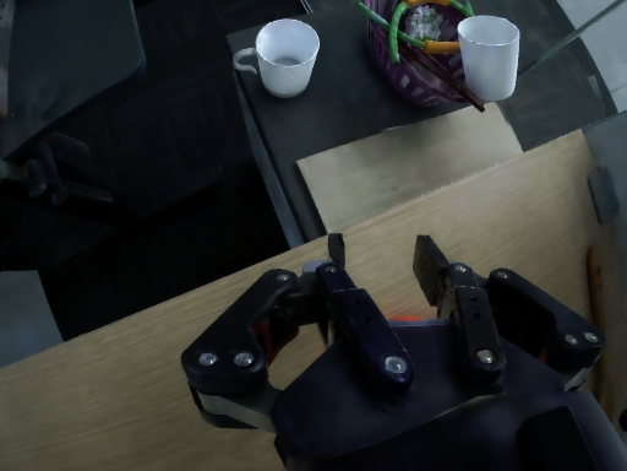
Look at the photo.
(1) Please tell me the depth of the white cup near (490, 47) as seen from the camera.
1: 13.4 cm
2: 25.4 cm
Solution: 2
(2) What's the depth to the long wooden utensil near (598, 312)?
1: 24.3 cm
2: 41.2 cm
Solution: 1
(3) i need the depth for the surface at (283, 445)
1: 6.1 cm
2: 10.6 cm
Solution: 1
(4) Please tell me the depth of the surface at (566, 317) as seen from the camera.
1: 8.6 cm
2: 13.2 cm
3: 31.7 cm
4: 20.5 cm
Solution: 1
